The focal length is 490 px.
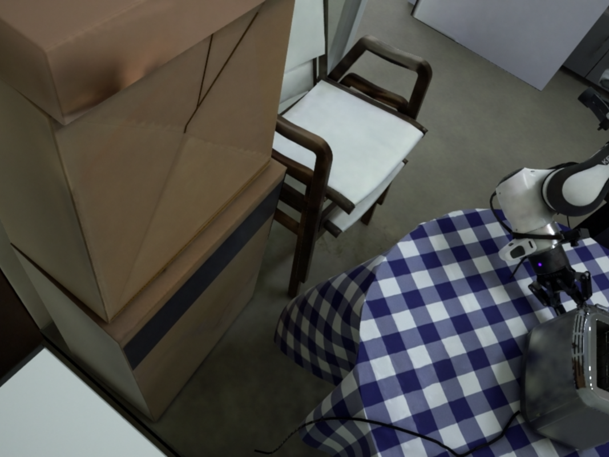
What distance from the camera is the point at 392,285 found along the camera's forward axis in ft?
3.643

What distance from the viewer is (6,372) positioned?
152.0cm

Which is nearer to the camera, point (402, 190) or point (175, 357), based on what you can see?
point (175, 357)

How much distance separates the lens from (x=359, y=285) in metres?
1.151

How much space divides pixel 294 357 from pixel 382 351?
49.1 centimetres

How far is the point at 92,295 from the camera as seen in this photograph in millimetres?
848

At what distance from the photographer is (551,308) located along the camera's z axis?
3.842 feet

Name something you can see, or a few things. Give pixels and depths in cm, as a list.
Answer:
- chair [334,125]: 163.4 cm
- toaster power cord [424,437]: 89.7 cm
- silver toaster [573,386]: 88.5 cm

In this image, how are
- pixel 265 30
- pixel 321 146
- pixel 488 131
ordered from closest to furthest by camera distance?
1. pixel 265 30
2. pixel 321 146
3. pixel 488 131

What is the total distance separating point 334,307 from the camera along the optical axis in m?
1.224

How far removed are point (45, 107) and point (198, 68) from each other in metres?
0.296

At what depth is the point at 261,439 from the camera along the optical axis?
1581 millimetres

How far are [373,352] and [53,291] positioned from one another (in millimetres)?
668

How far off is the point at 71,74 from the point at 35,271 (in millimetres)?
676

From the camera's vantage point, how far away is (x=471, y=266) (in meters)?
1.187

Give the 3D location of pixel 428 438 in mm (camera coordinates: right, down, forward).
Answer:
(224, 380, 895)

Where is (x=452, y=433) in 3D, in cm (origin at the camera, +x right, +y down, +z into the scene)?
(28.8, 39.8, 96.0)

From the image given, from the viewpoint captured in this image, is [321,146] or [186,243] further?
[321,146]
